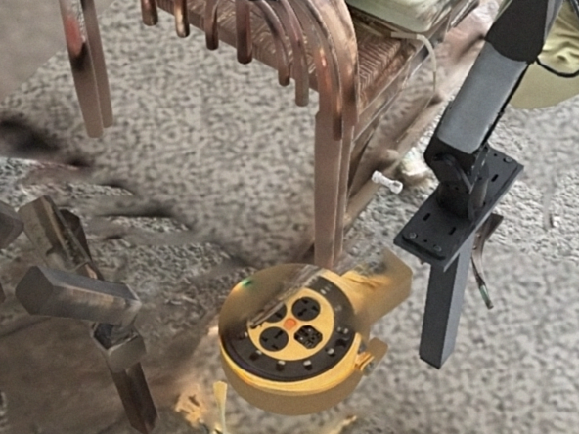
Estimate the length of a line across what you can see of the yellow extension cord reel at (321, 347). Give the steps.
Real span ≈ 23.2 cm
Edge pixels: (307, 264), (332, 406)
Span in the image = sqrt((332 - 307)^2 + (406 - 264)^2) = 144 px
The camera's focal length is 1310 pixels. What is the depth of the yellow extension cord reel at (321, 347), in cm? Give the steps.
Distance from the camera = focal length * real span / span in the image = 1310 * 23.2 / 144 = 211.1 cm
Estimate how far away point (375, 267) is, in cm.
211.4
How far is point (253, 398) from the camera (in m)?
2.06
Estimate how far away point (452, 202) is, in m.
1.74
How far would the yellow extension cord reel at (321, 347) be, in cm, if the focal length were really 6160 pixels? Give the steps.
Distance from the camera = focal length * real span / span in the image = 6160 * 23.2 / 144 = 992.4 cm
